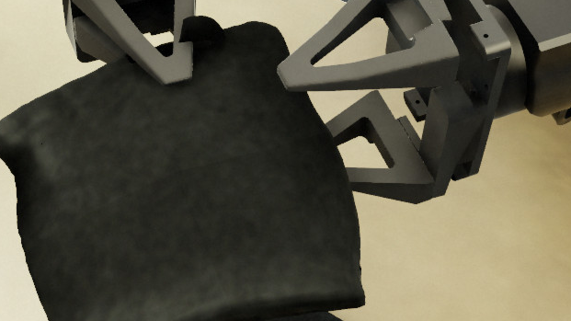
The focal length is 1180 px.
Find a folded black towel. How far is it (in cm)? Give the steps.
Location: (268, 198)
Endpoints: (20, 236), (336, 144)
Span in pixels = sqrt((336 - 20)^2 + (236 - 144)^2) = 329 px
True span ≈ 15.8 cm
Depth = focal length * true span / span in pixels = 1180 * 15.8 / 329 = 56.7 cm
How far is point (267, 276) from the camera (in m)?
0.528
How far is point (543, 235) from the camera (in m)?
0.747
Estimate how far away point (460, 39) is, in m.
0.578
